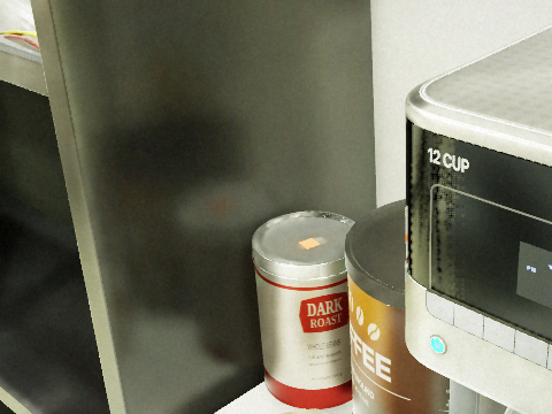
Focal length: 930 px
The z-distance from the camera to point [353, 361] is 72.2 centimeters.
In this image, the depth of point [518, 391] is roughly 42.1 centimeters.
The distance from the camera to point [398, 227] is 71.7 centimeters.
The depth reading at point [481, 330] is 42.2 centimeters.
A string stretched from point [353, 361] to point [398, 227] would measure 10.9 centimeters.
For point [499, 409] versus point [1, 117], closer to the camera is point [499, 409].
